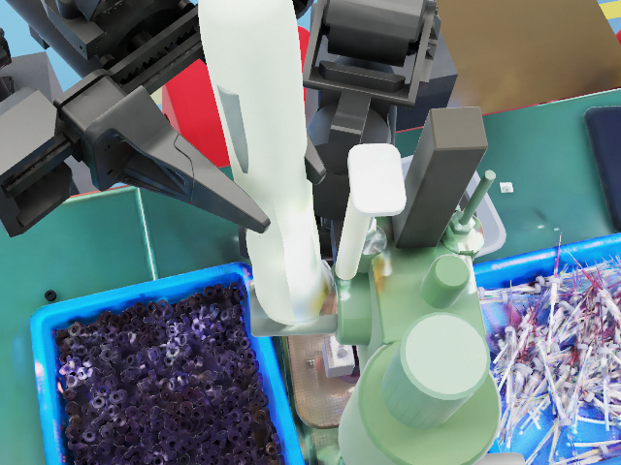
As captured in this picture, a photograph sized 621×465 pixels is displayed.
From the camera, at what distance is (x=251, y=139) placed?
11.38 inches

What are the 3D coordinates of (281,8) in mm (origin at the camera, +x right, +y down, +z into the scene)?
(-9, -74, 247)

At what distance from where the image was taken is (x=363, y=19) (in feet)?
1.568

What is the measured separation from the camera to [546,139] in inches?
33.11

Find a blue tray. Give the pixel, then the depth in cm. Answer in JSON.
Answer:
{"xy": [280, 415], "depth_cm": 66.1}

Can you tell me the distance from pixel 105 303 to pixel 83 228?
109 millimetres

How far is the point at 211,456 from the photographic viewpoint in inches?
25.92

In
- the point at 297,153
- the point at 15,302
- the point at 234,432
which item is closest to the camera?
the point at 297,153

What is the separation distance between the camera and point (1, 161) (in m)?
0.264

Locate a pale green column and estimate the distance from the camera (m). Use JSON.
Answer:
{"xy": [258, 130], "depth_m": 0.284}

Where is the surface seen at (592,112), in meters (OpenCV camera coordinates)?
(0.312, -0.133, 0.844)

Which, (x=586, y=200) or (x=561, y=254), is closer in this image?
(x=561, y=254)

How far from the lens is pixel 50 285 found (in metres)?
0.744

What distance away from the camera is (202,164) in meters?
0.300

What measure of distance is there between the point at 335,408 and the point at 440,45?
1.516 feet

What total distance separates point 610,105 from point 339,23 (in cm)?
50.0

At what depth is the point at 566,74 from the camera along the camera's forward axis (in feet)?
4.116

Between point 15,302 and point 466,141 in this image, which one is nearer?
point 466,141

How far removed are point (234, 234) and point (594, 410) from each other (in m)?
0.381
